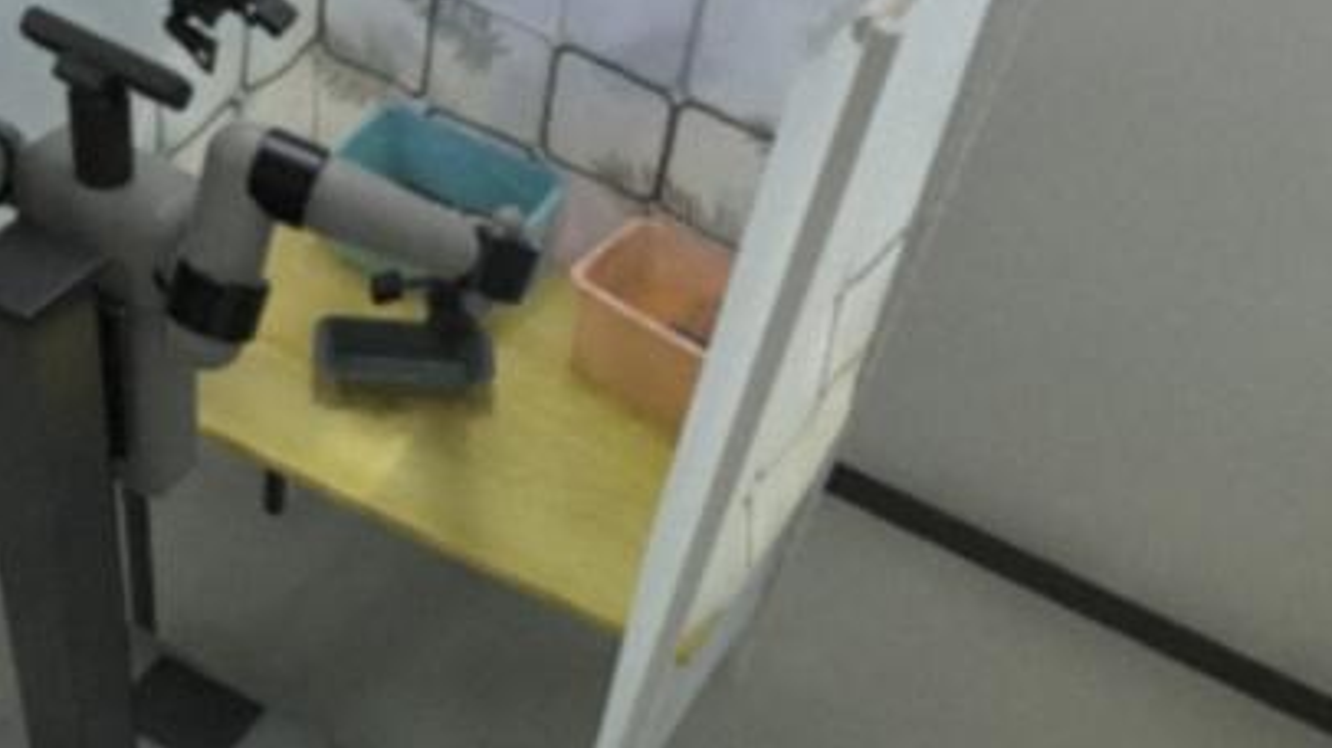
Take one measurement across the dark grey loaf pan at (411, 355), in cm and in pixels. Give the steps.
True size ≈ 25.6 cm
Edge pixels: (312, 352), (494, 364)
Size in the image = √((494 − 312)² + (364 − 352)²) = 182 px
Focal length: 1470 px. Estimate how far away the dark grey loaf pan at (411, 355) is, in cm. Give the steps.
Distance from the camera = focal length × true size / size in the image = 1470 × 25.6 / 182 = 206.8 cm
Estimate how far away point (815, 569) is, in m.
3.118
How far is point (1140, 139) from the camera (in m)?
2.492
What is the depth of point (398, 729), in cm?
265.1
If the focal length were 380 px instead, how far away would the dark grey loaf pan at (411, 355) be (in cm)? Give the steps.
Distance from the camera = focal length × true size / size in the image = 380 × 25.6 / 182 = 53.5 cm
